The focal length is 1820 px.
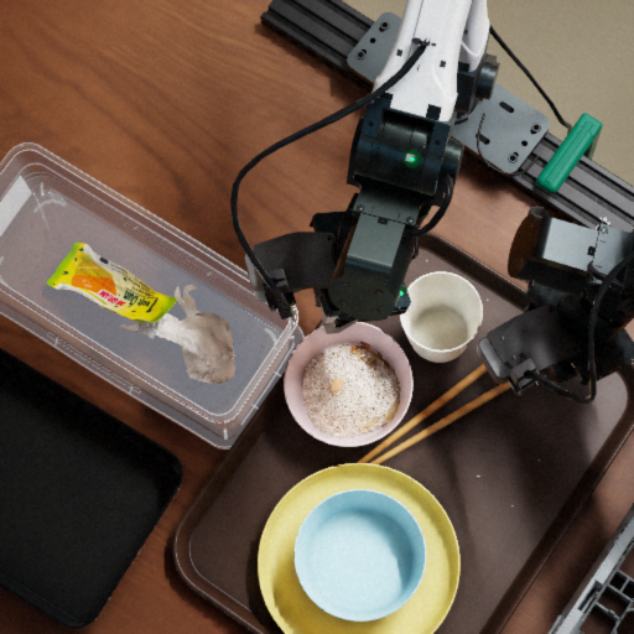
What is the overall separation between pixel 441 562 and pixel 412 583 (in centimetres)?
4.4

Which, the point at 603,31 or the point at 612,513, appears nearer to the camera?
the point at 612,513

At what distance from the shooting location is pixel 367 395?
170.3 centimetres

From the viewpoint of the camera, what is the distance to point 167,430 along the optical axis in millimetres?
1727

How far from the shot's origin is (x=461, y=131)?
5.737 feet

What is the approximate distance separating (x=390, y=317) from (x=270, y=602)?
0.29 meters

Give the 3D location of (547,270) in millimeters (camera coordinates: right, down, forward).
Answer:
(194, -39, 1528)

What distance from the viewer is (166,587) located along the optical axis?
168.9 centimetres

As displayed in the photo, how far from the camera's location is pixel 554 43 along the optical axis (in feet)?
8.60

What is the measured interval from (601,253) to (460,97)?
8.35 inches

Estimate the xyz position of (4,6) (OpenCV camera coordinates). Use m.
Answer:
(-0.317, -0.314, 1.845)

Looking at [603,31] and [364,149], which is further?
[603,31]

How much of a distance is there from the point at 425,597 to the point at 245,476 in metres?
0.20

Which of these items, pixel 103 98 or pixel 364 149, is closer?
pixel 364 149

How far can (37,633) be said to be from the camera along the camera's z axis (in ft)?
5.52

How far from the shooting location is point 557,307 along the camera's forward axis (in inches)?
63.94

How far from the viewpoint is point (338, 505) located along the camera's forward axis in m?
1.67
